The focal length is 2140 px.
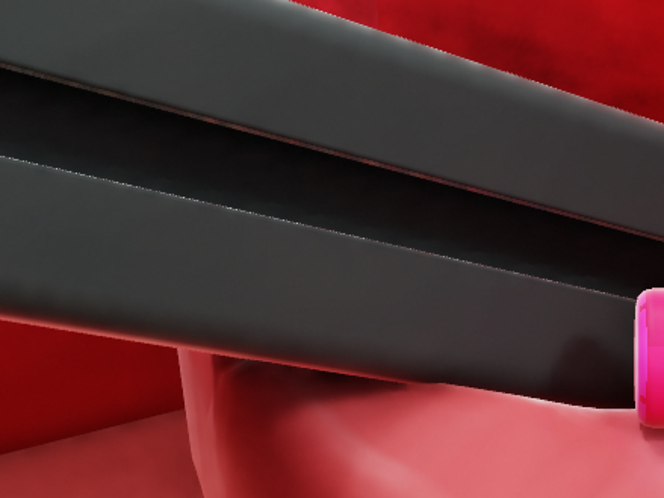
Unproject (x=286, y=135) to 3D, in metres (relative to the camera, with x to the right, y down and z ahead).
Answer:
(-0.005, -0.012, 0.233)

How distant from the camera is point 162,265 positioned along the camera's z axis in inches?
8.73

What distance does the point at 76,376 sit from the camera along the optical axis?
13.38 inches

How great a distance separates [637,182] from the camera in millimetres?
274

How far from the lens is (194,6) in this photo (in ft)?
0.730

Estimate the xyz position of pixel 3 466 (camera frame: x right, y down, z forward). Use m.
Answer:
(-0.052, 0.034, 0.338)

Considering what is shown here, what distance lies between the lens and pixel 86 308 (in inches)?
8.51

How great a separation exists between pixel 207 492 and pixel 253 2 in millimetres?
92

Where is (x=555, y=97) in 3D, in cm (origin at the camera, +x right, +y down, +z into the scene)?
(2.8, -1.9, 26.3)

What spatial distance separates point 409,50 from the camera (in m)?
0.245

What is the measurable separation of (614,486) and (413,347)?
29 millimetres

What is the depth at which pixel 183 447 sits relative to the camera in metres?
0.339

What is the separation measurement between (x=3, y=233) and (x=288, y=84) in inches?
1.56

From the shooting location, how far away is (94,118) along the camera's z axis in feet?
0.755

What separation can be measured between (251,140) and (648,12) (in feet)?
0.388

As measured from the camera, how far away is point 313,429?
0.248 meters
